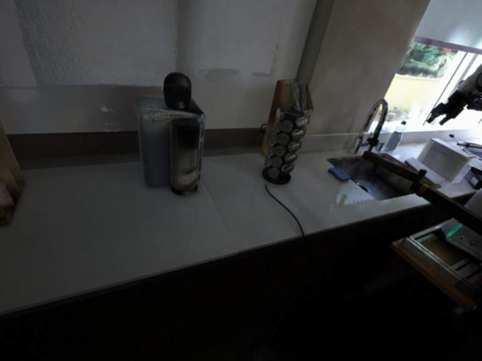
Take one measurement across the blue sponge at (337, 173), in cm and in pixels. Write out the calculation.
True size ≈ 10.8 cm
Edge pixels: (331, 168), (347, 180)
Size in pixels = √((347 - 331)² + (180 - 168)²) = 20 px
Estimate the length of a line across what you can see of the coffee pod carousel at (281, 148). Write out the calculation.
True size ≈ 36.5 cm
Edge pixels: (271, 182), (296, 106)
Size in pixels = √((296 - 271)² + (182 - 106)²) = 80 px
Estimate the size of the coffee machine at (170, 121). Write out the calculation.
True size ≈ 45.1 cm
Edge pixels: (167, 75), (177, 194)
Size in pixels = √((177 - 167)² + (194 - 75)²) = 119 px
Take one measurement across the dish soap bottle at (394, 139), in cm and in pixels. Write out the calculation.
True size ≈ 20.3 cm
Edge pixels: (388, 152), (402, 124)
Size in pixels = √((402 - 388)² + (152 - 124)²) = 31 px
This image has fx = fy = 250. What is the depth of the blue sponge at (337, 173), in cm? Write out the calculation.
Depth = focal length · true size / size in pixels = 250 · 10.8 / 20 = 135.0 cm
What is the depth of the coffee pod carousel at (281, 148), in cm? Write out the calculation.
Depth = focal length · true size / size in pixels = 250 · 36.5 / 80 = 114.1 cm
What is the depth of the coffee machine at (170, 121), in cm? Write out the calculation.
Depth = focal length · true size / size in pixels = 250 · 45.1 / 119 = 94.7 cm
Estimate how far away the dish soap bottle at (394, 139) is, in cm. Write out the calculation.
Depth = focal length · true size / size in pixels = 250 · 20.3 / 31 = 163.7 cm
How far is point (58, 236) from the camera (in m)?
0.77
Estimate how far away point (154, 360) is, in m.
1.11
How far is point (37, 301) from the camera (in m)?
0.61
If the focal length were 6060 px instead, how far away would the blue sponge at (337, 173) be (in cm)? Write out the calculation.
Depth = focal length · true size / size in pixels = 6060 · 10.8 / 20 = 3272.4 cm
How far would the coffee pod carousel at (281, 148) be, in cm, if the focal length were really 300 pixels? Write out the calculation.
Depth = focal length · true size / size in pixels = 300 · 36.5 / 80 = 136.9 cm
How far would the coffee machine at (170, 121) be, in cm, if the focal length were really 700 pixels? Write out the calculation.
Depth = focal length · true size / size in pixels = 700 · 45.1 / 119 = 265.3 cm
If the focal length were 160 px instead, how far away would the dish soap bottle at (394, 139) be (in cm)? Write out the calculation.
Depth = focal length · true size / size in pixels = 160 · 20.3 / 31 = 104.8 cm
